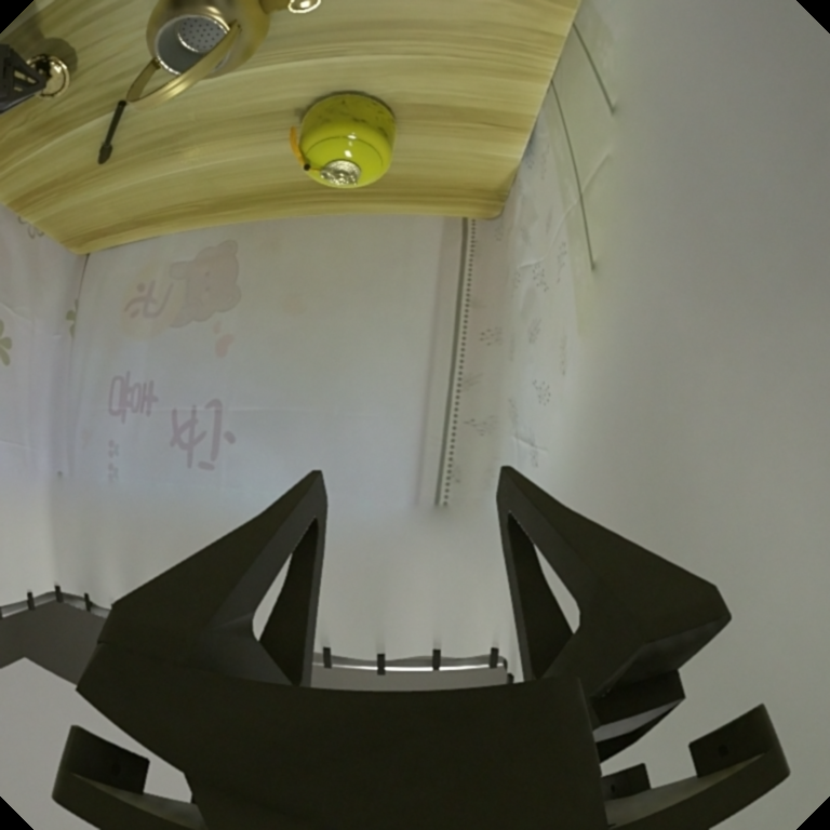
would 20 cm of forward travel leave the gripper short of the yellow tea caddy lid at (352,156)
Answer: yes
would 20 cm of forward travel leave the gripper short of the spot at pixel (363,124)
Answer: yes
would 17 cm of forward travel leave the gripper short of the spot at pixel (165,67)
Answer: yes
